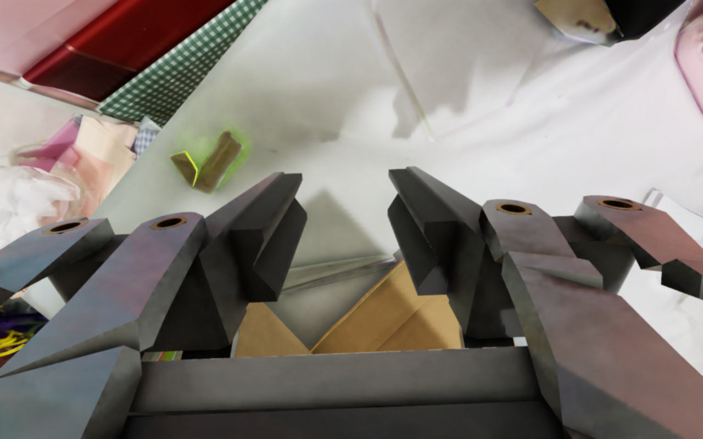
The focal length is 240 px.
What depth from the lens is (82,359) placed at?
0.067ft

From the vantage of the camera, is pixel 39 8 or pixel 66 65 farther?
pixel 66 65

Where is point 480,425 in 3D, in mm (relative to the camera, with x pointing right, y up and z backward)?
(10, -16, -19)

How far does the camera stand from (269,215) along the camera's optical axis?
0.062 m

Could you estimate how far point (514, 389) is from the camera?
23 mm

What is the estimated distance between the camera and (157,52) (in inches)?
21.49

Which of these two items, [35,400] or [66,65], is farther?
[66,65]

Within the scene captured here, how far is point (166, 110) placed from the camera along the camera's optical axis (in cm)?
69.5

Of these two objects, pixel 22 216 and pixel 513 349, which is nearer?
pixel 513 349

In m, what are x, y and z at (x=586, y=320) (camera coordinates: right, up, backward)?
(0.021, -0.009, -0.022)

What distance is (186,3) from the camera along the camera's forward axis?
48.8cm

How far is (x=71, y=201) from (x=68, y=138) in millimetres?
232

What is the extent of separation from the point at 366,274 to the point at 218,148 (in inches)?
5.44

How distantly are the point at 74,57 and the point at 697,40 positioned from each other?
2.670 ft

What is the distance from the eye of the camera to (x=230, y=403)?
22 millimetres

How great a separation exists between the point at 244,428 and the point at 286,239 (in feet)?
0.213

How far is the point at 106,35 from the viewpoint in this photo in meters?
0.445
